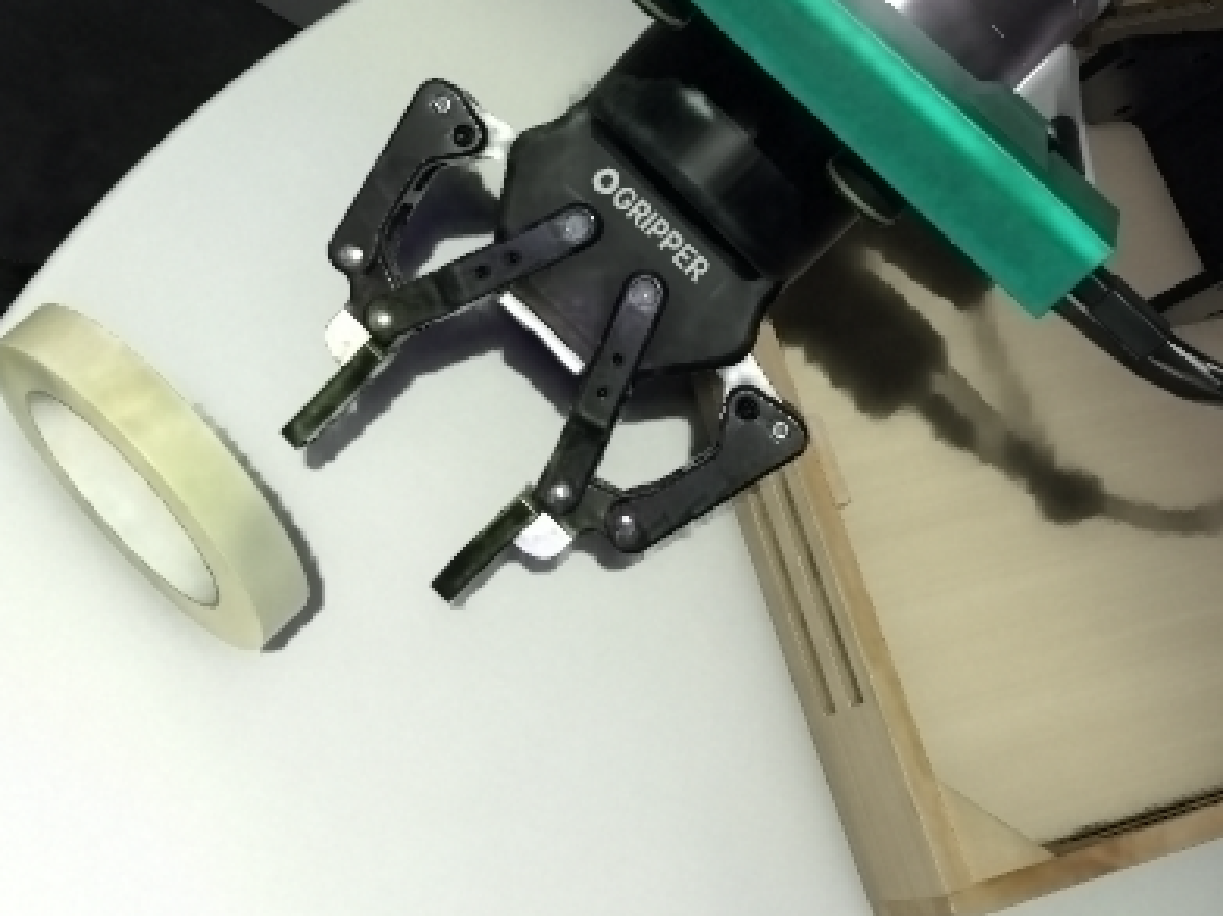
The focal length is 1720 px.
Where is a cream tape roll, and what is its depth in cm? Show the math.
Location: (86, 395)
Endpoints: (18, 325), (284, 624)
Size in the image = √((284 - 18)² + (624 - 325)²) = 400 px
Real size ≈ 10.7 cm
Distance from the camera = focal length · real size / size in the image = 1720 · 10.7 / 400 = 46.0 cm
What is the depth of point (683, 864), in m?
0.528
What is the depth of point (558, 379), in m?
0.579
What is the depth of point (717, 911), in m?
0.524
